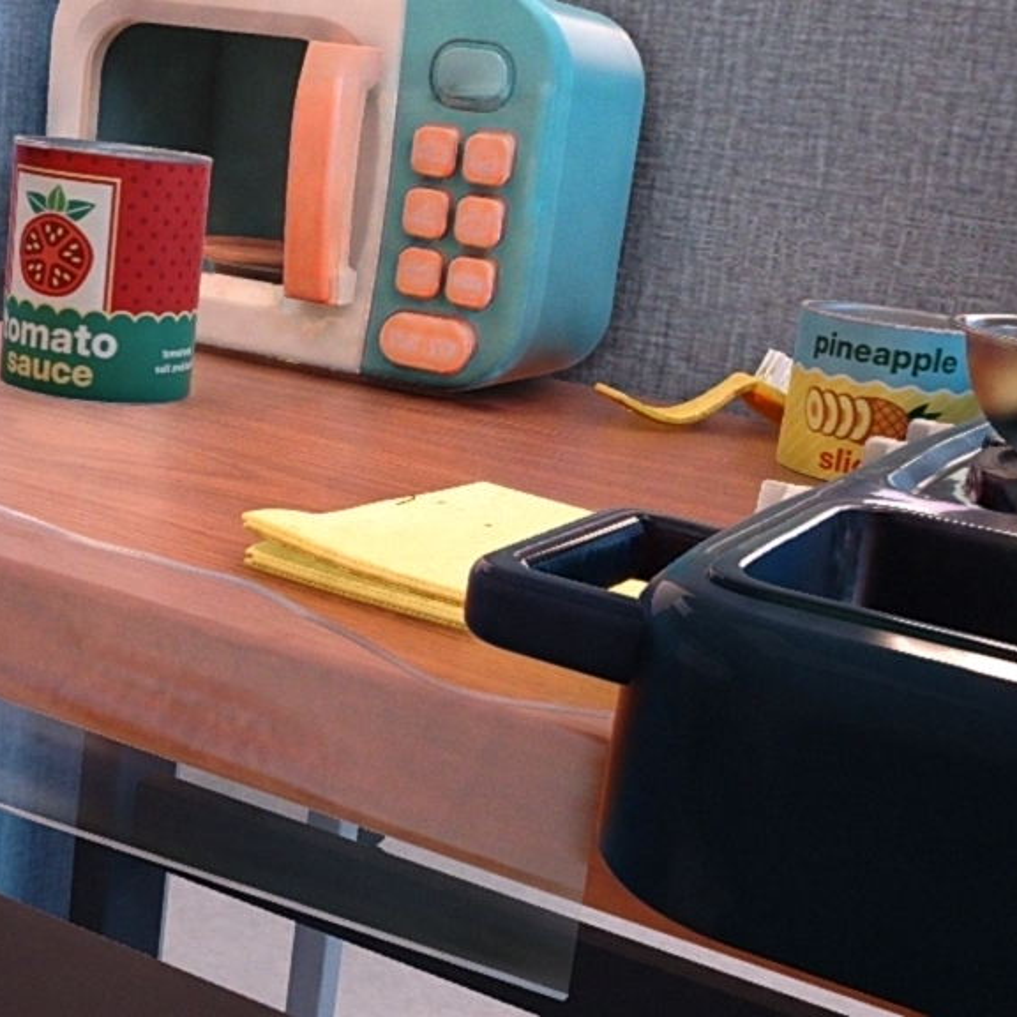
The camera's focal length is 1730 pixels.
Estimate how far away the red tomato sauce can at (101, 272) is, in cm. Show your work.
Actual span ≈ 6.3 cm
Edges: (7, 264), (200, 281)
Span in the image = √((200 − 7)² + (281 − 264)²) = 194 px
Depth = focal length × actual span / span in the image = 1730 × 6.3 / 194 = 56.2 cm
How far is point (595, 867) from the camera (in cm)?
31.5
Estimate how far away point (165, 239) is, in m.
0.558
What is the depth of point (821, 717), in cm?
22.5
